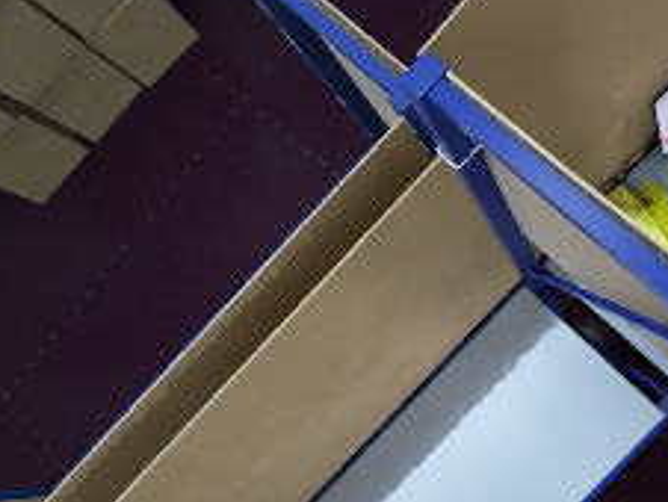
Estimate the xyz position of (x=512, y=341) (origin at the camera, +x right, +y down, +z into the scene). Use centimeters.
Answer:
(36.5, 18.3, 110.0)

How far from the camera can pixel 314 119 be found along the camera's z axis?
2495 mm

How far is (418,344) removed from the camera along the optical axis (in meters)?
1.01

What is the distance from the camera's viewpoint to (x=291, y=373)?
2.594 ft

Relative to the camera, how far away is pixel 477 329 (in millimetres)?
1144

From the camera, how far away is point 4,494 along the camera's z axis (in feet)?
4.62

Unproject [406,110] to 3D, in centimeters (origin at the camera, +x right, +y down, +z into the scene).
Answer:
(9.5, -16.0, 70.7)

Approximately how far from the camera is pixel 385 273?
30.31 inches

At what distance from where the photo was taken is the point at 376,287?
78.1 cm

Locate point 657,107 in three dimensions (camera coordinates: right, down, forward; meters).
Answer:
(0.583, -0.261, 0.966)

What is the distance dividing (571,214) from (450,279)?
0.47 metres

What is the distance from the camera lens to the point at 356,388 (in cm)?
96.4

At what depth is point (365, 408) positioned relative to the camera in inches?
41.58
